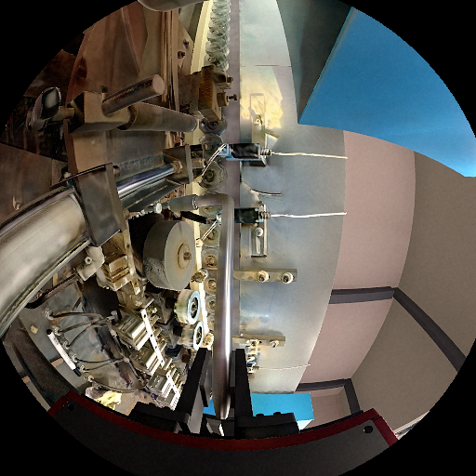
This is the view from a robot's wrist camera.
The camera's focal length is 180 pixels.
Q: Along the approach direction, how far must the gripper still advance to reach the large grey roller located at column 166, row 239? I need it in centimeters. Return JSON.
A: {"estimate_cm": 14.0}
Q: What left-right and up-down translation of the end effector aligns it with the large grey roller located at column 166, row 239, leaving depth alone? I need it in centimeters. Return JSON. Positive means left and down.
A: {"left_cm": 9.2, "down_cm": -8.5}
